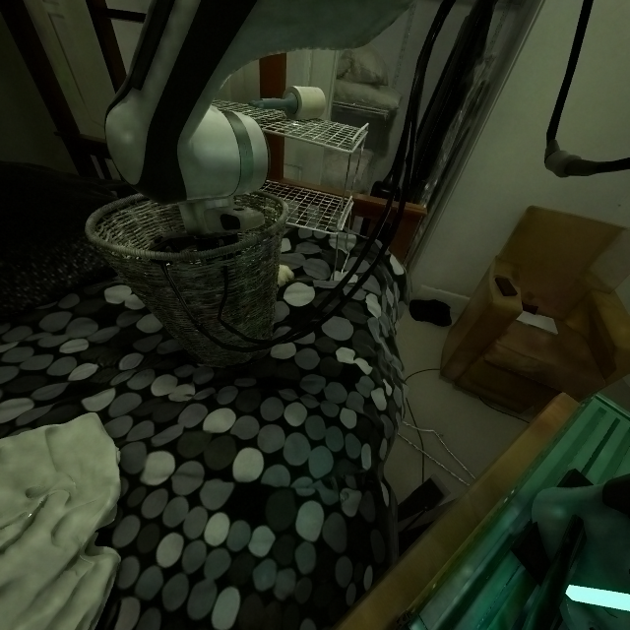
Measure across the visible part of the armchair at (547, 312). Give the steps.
Actual span ≈ 100.3 cm
Edge pixels: (523, 412), (572, 213)
Span in pixels = √((572 − 523)² + (412 − 213)²) = 205 px
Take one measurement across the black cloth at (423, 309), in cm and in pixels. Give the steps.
Actual span ≈ 30.2 cm
Edge pixels: (409, 306), (449, 315)
Span in pixels = √((449 − 409)² + (315 − 306)²) = 41 px
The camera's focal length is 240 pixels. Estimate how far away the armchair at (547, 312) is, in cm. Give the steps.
Distance = focal length × actual span ÷ span in pixels = 240 × 100.3 ÷ 205 = 117.4 cm
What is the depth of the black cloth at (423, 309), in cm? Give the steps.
Distance = focal length × actual span ÷ span in pixels = 240 × 30.2 ÷ 41 = 176.8 cm
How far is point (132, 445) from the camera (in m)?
0.335
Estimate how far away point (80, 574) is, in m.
0.233
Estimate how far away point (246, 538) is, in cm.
30.5
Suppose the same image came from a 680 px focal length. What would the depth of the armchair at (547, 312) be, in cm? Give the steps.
Distance = focal length × actual span ÷ span in pixels = 680 × 100.3 ÷ 205 = 332.7 cm
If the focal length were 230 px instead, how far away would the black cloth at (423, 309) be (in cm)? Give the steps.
Distance = focal length × actual span ÷ span in pixels = 230 × 30.2 ÷ 41 = 169.4 cm
